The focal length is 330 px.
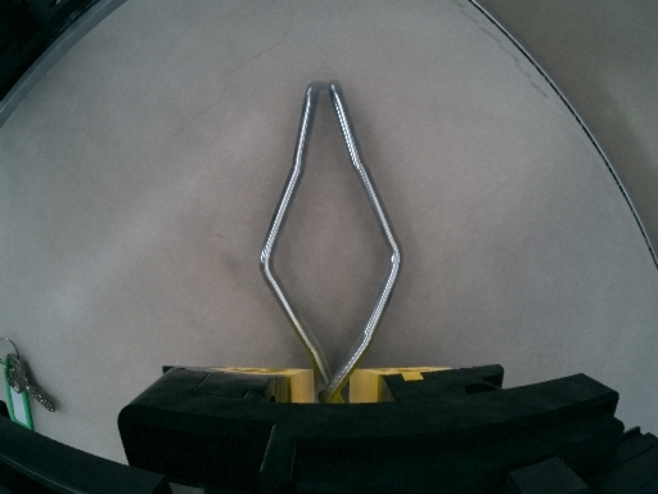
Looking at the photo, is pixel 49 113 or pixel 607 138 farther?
pixel 607 138

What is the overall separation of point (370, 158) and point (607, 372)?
0.177m

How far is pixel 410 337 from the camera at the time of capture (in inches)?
5.13

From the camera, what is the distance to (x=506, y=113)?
0.450ft

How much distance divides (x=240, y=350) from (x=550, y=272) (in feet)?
0.477

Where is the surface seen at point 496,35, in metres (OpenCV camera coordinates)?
(0.093, -0.117, 0.140)

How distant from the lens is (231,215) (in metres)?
0.132

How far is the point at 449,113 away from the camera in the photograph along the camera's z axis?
5.37 inches

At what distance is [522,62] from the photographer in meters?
0.140

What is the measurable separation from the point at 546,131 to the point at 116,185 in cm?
21.4

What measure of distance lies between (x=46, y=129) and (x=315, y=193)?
162mm

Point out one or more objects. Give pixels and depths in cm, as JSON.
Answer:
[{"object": "key", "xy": [14, 375], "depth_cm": 11.8}]

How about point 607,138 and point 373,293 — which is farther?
point 607,138

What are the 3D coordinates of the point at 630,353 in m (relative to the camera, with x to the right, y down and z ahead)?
(0.180, 0.063, 0.132)

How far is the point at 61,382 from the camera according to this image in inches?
4.90

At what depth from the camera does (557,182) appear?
136mm

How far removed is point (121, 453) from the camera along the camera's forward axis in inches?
4.85

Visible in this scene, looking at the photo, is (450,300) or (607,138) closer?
(450,300)
